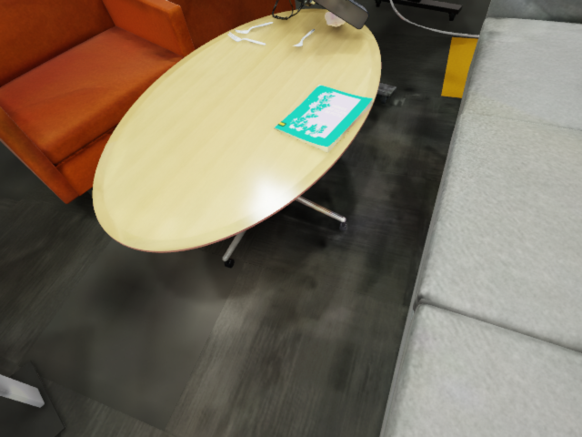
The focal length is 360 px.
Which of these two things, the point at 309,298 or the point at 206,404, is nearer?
the point at 206,404

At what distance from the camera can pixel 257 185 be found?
3.068ft

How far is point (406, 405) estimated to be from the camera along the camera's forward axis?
0.702 m

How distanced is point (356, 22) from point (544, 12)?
34.05 inches

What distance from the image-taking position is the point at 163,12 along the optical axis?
1.462 m

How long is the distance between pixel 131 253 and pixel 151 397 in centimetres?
59.5

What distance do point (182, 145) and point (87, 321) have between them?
0.797 m

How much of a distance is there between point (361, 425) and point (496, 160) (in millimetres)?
857

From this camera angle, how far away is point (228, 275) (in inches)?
55.22

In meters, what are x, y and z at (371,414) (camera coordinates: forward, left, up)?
(1.071, -0.239, -0.581)

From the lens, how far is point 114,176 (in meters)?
1.014

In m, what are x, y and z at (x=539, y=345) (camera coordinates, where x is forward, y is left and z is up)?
(0.743, -0.512, -0.261)

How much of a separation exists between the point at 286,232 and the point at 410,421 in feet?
2.977

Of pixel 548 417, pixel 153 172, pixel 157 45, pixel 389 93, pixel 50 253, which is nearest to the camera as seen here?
pixel 548 417

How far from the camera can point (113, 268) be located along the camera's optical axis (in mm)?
1479

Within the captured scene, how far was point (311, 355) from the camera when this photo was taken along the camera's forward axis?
3.905 ft

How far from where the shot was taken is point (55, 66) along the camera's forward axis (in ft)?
5.344

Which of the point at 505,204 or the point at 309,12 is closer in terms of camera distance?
the point at 505,204

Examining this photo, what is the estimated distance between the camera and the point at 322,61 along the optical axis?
4.066 ft

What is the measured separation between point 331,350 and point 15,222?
61.68 inches

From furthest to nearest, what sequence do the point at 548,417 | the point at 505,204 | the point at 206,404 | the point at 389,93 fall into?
1. the point at 389,93
2. the point at 206,404
3. the point at 505,204
4. the point at 548,417

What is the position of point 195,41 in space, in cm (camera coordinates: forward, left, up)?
(202.9, 53.9, 99.4)
